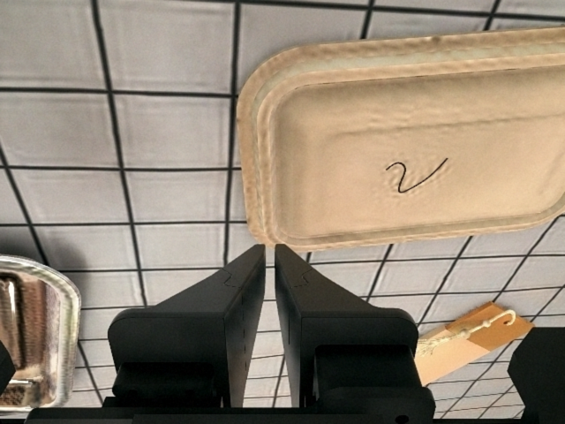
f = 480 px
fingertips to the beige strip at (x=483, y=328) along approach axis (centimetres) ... 11.2
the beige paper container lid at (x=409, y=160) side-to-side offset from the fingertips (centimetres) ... right 6.2
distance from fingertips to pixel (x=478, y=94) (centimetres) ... 10.6
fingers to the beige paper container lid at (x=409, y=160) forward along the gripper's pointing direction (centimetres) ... 4.3
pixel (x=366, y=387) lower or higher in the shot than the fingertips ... lower
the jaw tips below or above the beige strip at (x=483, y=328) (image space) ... above
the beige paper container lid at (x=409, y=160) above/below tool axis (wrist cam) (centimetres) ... up 2.0
